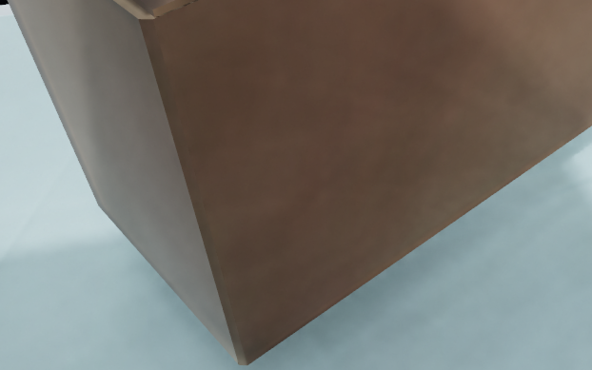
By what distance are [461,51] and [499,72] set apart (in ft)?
0.09

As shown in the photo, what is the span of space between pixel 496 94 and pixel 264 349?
11.9cm

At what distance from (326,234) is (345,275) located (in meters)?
0.03

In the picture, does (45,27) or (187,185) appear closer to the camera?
(187,185)

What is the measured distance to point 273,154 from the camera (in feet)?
0.57

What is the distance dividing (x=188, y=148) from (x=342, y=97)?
4.6 cm

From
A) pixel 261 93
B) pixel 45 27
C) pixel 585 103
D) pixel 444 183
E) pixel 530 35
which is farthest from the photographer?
pixel 585 103

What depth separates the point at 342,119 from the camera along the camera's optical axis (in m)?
0.18

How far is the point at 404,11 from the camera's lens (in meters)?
0.17

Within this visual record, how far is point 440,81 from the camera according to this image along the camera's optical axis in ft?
0.66

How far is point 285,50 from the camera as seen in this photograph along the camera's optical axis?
0.510 feet

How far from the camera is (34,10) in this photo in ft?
0.64

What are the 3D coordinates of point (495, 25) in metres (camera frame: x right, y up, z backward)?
(0.061, 0.049, -0.204)

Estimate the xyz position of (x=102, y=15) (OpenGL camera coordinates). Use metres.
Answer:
(-0.042, 0.037, -0.147)

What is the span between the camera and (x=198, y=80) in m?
0.14

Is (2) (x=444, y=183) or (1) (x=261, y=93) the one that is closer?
(1) (x=261, y=93)

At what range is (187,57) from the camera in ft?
0.46

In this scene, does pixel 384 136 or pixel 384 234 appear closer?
pixel 384 136

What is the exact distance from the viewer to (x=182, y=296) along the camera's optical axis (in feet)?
0.80

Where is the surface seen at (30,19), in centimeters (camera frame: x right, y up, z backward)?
(-8.0, 5.0, -20.3)

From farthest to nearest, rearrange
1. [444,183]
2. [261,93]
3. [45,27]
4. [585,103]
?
[585,103] > [444,183] > [45,27] > [261,93]

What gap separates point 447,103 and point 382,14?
5.3cm
